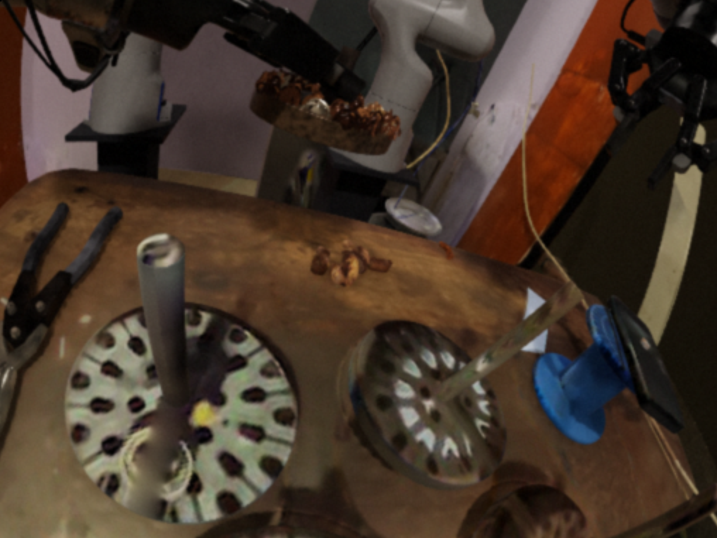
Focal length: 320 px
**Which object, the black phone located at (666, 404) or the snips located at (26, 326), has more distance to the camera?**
the black phone

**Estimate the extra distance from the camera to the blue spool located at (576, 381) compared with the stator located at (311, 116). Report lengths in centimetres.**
10.4 cm

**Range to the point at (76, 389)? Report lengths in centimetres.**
12.9 cm

